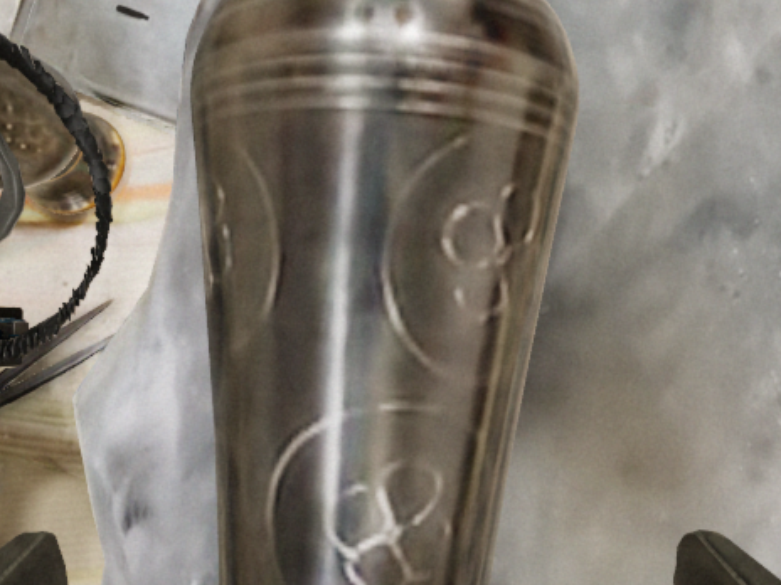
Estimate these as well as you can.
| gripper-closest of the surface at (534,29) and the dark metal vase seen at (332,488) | The dark metal vase seen at (332,488). |
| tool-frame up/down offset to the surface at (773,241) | 0.013 m down. |
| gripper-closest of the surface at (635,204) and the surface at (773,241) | The surface at (635,204). |
